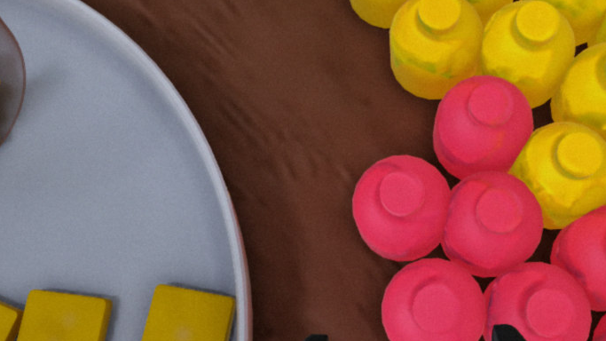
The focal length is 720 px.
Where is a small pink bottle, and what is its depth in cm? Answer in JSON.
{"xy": [418, 201], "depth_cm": 18.1}
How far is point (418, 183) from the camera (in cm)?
18.2
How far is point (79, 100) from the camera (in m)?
0.22
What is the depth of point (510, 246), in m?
0.19
